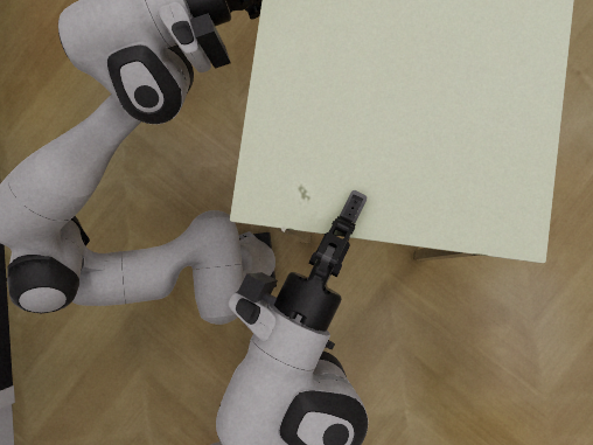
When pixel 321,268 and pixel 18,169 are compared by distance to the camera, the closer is pixel 321,268.
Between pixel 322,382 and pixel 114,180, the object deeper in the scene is pixel 114,180.
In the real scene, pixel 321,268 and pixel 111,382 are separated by 115.2cm, point to point.
